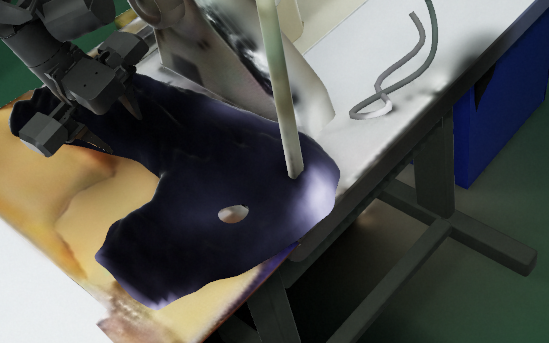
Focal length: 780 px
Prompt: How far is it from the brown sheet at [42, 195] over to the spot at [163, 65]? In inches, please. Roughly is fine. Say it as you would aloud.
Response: Eleven inches

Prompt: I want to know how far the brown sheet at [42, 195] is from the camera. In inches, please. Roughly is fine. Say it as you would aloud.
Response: Forty-one inches

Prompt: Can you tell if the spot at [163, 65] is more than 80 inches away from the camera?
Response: No

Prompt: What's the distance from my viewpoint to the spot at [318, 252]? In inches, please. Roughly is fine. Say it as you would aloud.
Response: Fifty-four inches

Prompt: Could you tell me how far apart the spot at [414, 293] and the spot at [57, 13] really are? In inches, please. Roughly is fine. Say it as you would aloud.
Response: Forty-three inches

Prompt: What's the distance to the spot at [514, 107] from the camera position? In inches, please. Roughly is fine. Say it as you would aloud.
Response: Seventy-three inches

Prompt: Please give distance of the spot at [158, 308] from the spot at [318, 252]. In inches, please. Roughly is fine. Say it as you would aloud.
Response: Twenty-one inches

